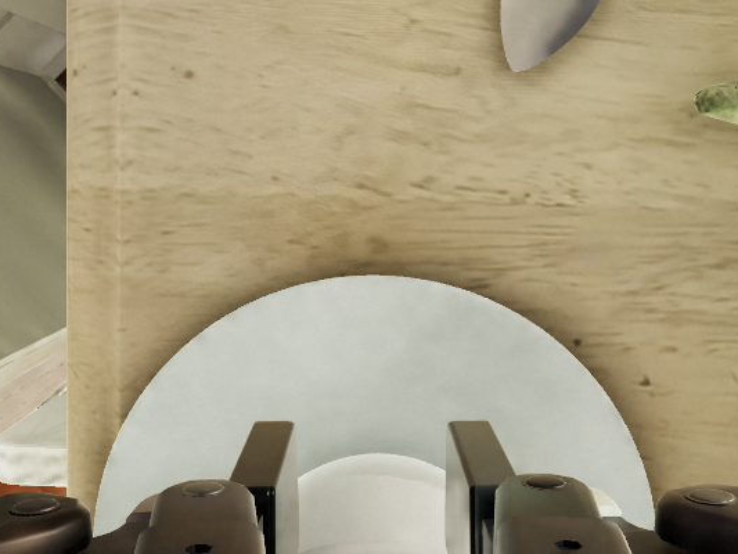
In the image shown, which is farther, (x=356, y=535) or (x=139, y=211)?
(x=139, y=211)

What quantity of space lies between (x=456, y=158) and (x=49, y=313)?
0.392m

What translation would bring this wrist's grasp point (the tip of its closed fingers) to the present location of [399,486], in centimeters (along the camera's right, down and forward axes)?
(0.7, 1.4, 6.4)

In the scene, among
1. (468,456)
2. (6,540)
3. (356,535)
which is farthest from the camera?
(356,535)

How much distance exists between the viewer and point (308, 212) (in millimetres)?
296

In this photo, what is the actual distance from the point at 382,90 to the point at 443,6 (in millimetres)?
31

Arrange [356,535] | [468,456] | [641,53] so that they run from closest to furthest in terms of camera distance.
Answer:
[468,456] < [356,535] < [641,53]

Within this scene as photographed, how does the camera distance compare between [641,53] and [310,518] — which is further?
[641,53]

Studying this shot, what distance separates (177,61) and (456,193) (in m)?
0.095

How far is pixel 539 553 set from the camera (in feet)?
0.265

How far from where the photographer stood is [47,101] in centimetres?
104.1

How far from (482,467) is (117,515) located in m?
0.192

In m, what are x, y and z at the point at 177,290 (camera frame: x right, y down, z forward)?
(-0.061, 0.004, 0.298)

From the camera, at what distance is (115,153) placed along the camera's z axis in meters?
0.295

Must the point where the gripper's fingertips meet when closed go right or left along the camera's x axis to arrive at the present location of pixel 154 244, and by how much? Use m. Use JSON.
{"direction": "left", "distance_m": 0.068}

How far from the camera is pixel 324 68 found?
0.955ft

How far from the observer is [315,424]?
0.977 feet

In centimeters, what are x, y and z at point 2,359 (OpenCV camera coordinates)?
(-19.8, 4.4, 50.6)

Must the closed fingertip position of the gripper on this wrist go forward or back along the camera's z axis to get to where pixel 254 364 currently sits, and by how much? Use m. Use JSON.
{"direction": "forward", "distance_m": 0.131}

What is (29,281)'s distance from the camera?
2.020 ft

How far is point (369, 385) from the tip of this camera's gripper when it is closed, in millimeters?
138

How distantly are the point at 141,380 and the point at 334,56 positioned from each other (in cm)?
11.9

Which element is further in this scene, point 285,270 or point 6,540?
point 285,270

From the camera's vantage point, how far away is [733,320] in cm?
29.8

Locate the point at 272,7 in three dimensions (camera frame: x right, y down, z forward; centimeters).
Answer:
(-3.0, -8.3, 28.9)

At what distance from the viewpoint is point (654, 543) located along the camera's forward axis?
111 millimetres

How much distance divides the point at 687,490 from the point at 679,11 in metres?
0.215
